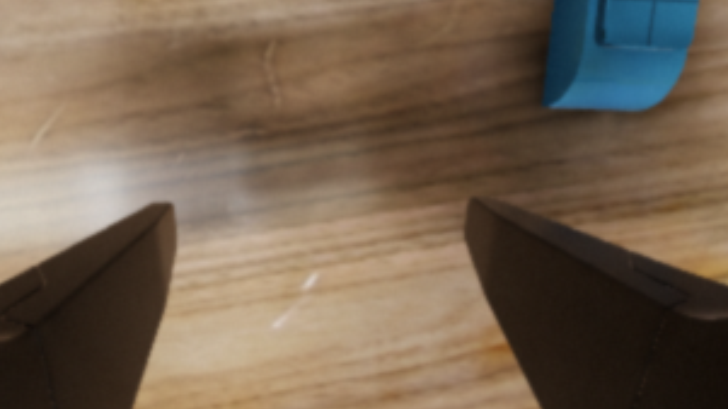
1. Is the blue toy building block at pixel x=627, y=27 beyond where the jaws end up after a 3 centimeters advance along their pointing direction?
Yes
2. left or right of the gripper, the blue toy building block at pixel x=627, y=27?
right
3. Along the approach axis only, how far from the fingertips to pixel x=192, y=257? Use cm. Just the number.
4.8
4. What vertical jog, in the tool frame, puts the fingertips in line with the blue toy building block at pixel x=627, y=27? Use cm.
up: 3.5
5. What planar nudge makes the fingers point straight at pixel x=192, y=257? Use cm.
left: 3.9 and down: 3.9
